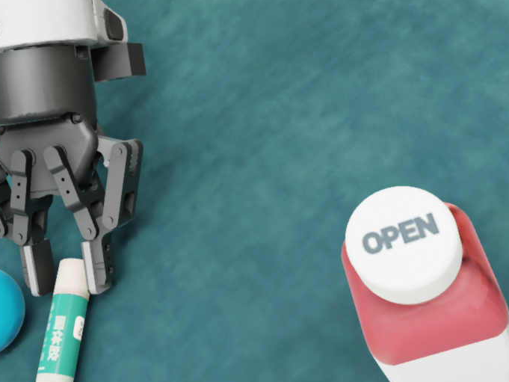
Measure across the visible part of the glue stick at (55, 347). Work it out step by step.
Actual size ≈ 2.4 cm
Edge pixels: (43, 345), (78, 352)
Size in the image = √((78 − 43)² + (352 − 345)²) = 36 px
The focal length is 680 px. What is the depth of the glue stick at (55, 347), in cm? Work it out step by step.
Distance from the camera = focal length × actual size ÷ size in the image = 680 × 2.4 ÷ 36 = 45.3 cm
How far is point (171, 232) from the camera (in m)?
0.501
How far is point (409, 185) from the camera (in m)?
0.452
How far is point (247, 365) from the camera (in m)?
0.430
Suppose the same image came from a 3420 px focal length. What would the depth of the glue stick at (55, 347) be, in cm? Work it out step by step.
Distance from the camera = focal length × actual size ÷ size in the image = 3420 × 2.4 ÷ 36 = 228.0 cm
